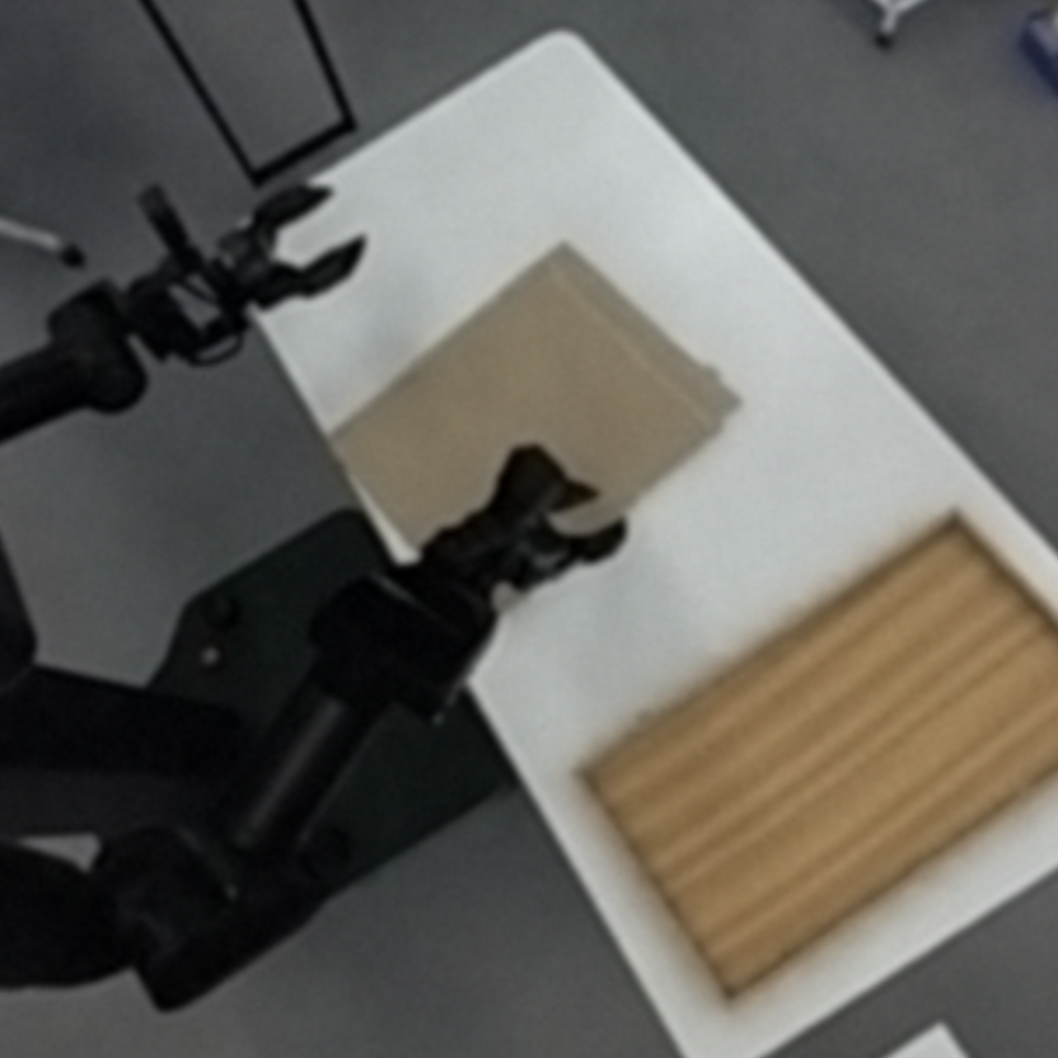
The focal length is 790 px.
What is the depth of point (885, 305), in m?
1.794
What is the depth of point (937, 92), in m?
1.944
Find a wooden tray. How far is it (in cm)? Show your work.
Position in the image: (913, 728)
Edges: (653, 886), (1041, 618)
Apparent size = sqrt((1041 - 653)^2 + (886 - 618)^2) = 472 px
Physical size: about 47.4 cm
Depth = focal length * physical size / apparent size = 790 * 47.4 / 472 = 79.3 cm
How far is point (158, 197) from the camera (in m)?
0.772
